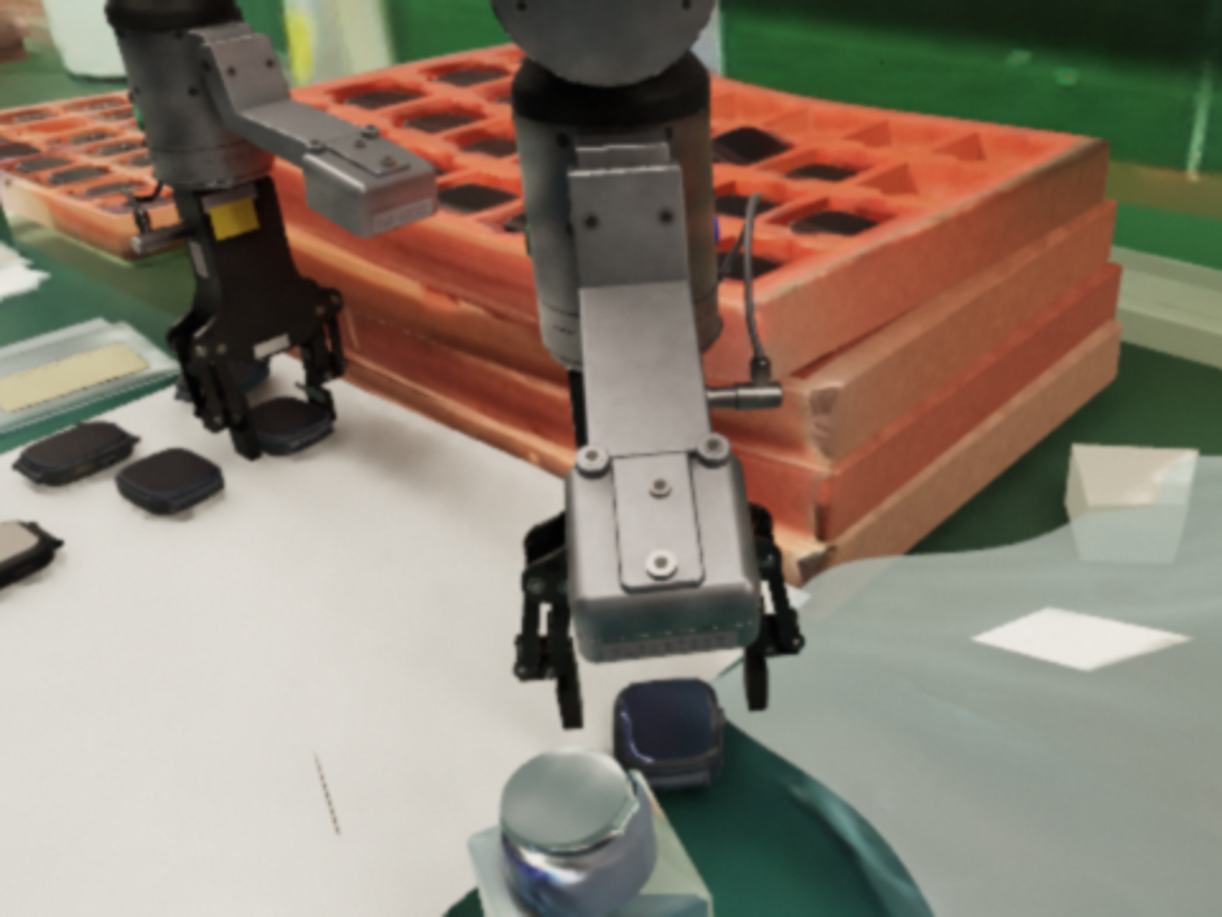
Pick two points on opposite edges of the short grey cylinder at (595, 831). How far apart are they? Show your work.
True size: about 3.8 cm
Edges: (502, 831), (654, 831)
Size in the image = 654 - 502 = 152 px
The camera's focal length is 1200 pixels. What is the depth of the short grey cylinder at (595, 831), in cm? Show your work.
Depth = focal length * true size / size in the image = 1200 * 3.8 / 152 = 30.0 cm
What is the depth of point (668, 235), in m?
0.32
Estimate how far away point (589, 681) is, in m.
0.50
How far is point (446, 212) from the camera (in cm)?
64.0
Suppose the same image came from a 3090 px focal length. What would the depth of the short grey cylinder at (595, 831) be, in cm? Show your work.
Depth = focal length * true size / size in the image = 3090 * 3.8 / 152 = 77.2 cm
